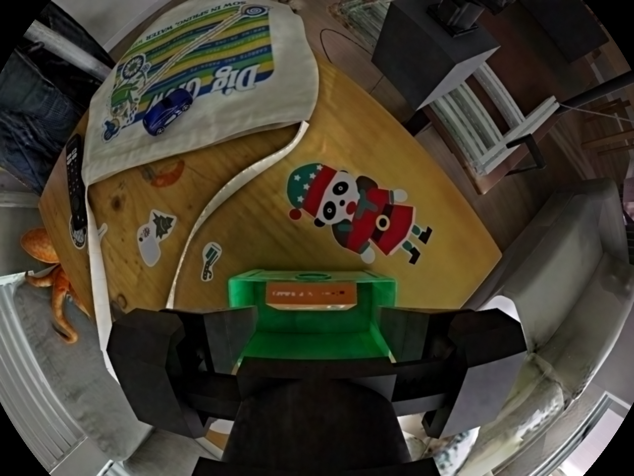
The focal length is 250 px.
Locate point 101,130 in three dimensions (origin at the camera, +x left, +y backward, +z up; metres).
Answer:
(0.313, -0.236, 0.156)

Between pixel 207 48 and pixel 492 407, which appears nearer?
pixel 492 407

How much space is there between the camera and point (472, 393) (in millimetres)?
70

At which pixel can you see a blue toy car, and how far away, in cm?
(164, 118), 22.2 cm

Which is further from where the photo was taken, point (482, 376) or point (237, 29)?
point (237, 29)

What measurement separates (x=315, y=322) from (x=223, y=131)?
225mm

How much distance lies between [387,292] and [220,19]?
40.4 centimetres

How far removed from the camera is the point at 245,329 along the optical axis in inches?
5.63

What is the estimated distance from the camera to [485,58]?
0.896ft

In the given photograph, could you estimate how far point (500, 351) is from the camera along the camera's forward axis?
0.070 metres

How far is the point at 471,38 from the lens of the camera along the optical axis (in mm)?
235

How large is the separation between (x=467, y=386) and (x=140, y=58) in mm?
490

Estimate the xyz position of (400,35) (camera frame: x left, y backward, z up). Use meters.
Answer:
(-0.133, -0.282, 0.320)

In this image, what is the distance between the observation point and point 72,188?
0.230 metres

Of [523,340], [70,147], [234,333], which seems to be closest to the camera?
[523,340]

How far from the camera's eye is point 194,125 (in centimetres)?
23.6

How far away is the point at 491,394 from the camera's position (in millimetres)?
71

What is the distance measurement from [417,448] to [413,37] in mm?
1352
